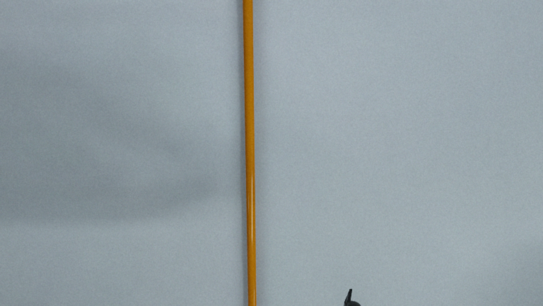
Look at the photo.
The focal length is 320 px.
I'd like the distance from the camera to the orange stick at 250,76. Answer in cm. 13.2
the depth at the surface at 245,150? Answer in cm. 13.9
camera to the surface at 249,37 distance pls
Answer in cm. 12.9
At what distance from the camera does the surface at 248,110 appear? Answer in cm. 13.5
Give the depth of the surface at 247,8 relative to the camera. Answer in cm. 12.7
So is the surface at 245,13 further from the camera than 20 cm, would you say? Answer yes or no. No.
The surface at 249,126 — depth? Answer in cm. 13.6
